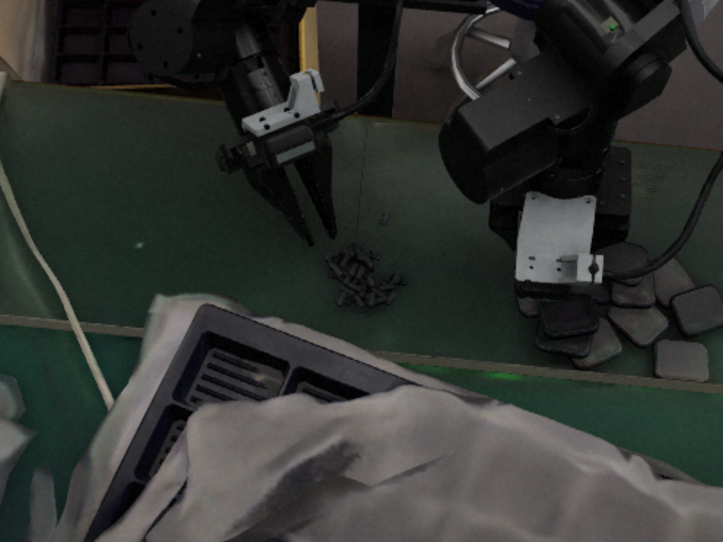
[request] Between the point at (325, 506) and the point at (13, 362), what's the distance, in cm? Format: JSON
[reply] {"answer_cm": 29.0}
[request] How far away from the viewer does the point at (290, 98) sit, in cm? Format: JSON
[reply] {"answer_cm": 73.3}
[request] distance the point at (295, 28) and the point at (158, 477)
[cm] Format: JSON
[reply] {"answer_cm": 101.7}
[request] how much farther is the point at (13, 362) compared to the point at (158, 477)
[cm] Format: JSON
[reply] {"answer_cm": 11.3}
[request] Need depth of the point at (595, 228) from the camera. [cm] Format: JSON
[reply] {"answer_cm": 73.9}
